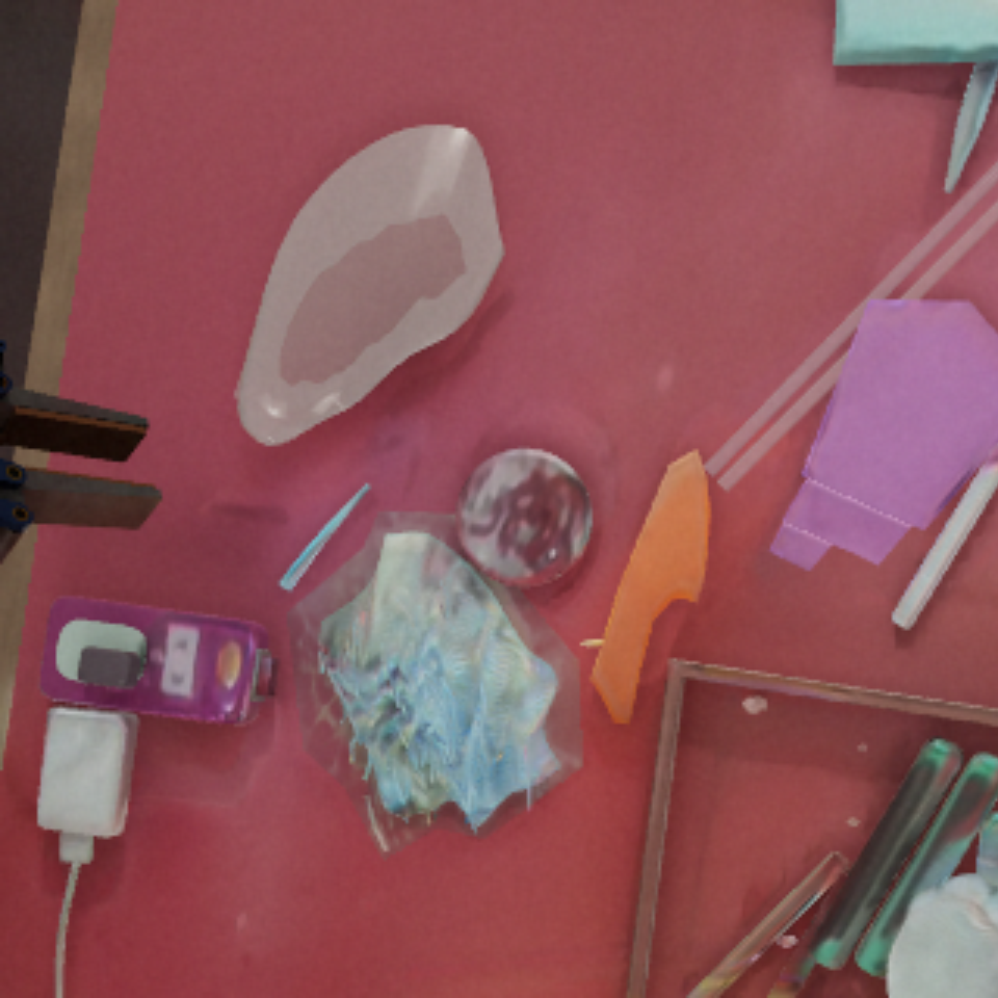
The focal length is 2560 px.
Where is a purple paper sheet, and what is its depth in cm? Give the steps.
Location: (887, 431)
Edge pixels: (870, 561), (972, 302)
Apparent size = √((972 - 870)² + (561 - 302)²) = 278 px
Real size ≈ 14.1 cm
Distance = focal length × real size / apparent size = 2560 × 14.1 / 278 = 129.8 cm
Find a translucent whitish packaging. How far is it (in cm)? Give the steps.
Location: (385, 229)
Edge pixels: (246, 358), (489, 181)
Apparent size = √((489 - 246)² + (358 - 181)²) = 301 px
Real size ≈ 15.2 cm
Distance = focal length × real size / apparent size = 2560 × 15.2 / 301 = 129.3 cm
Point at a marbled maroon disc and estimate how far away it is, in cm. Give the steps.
Location: (537, 494)
Edge pixels: (455, 517), (591, 517)
Apparent size = 591 - 455 = 136 px
Real size ≈ 6.9 cm
Distance = focal length × real size / apparent size = 2560 × 6.9 / 136 = 129.9 cm
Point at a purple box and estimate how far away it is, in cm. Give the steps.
Location: (79, 662)
Edge pixels: (43, 644), (276, 678)
Apparent size = √((276 - 43)² + (678 - 644)²) = 235 px
Real size ≈ 11.5 cm
Distance = focal length × real size / apparent size = 2560 × 11.5 / 235 = 125.3 cm
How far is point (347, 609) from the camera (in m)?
1.297
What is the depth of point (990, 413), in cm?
130.4
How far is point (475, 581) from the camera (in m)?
1.298
